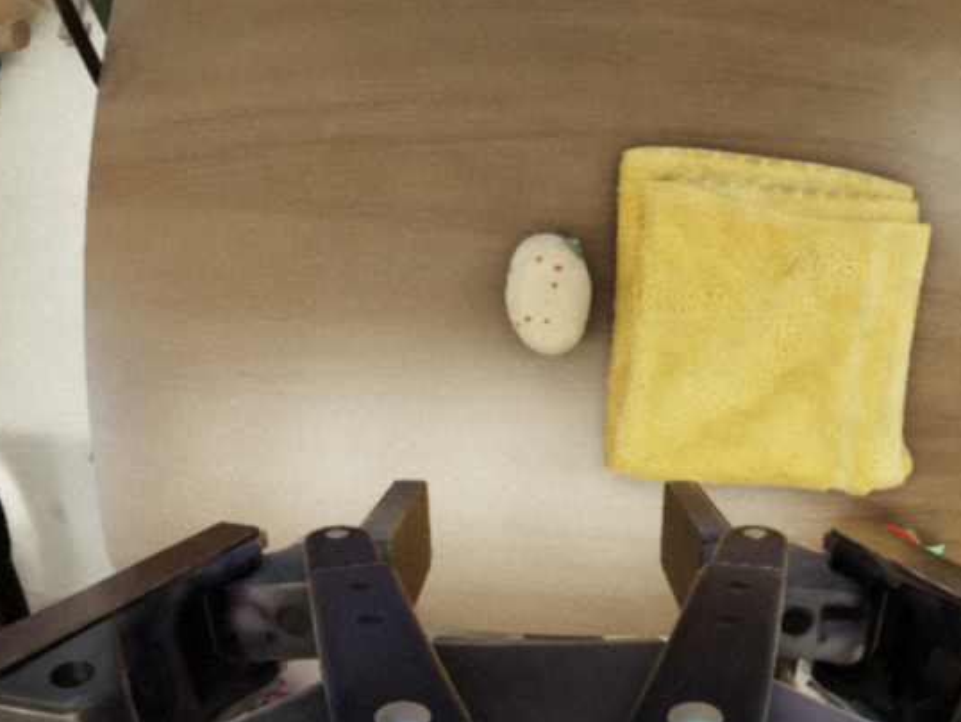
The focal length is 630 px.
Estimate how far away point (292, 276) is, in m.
0.34
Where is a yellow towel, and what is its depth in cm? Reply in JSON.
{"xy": [720, 245], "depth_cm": 30.8}
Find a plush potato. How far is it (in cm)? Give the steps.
Pixel: (540, 290)
Edges: (548, 234), (548, 353)
Size in the image = 353 - 234 = 119 px
Real size ~ 5.9 cm
Distance from the camera = focal length * real size / size in the image = 630 * 5.9 / 119 = 31.2 cm
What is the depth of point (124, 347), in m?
0.34
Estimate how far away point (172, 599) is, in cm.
7.4
